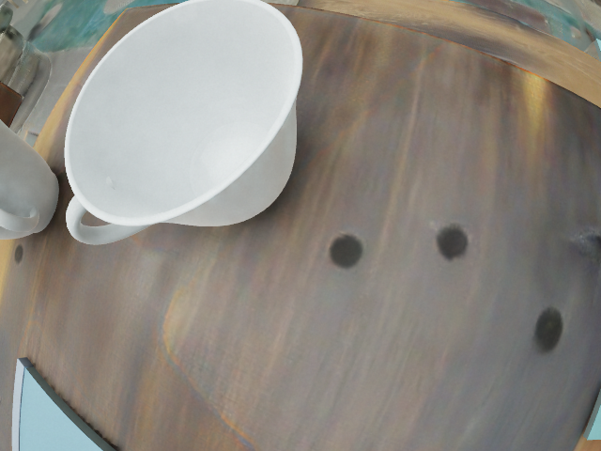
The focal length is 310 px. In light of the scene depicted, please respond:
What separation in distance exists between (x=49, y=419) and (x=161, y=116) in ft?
0.731

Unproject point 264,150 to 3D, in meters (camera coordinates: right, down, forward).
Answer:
(-0.009, -0.018, 0.072)

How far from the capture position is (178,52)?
0.363 ft

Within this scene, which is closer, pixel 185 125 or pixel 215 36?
pixel 215 36

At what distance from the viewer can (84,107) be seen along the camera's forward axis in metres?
0.093

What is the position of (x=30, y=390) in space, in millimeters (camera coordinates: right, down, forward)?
(-202, 123, 141)

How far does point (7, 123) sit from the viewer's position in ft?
1.497

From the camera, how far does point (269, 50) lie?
0.325 feet

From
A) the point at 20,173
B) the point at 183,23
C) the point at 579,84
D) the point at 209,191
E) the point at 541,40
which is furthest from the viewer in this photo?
the point at 541,40

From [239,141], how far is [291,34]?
0.083 m

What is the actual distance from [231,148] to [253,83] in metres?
0.039

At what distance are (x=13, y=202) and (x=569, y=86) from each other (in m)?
0.855

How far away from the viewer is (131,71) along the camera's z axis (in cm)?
10.5

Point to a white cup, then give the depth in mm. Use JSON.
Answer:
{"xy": [204, 101], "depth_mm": 141}

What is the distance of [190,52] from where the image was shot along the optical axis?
11.3 centimetres

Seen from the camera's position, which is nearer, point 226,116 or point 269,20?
point 269,20

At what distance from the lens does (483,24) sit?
49.1 centimetres

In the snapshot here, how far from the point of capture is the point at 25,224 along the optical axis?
0.396 feet
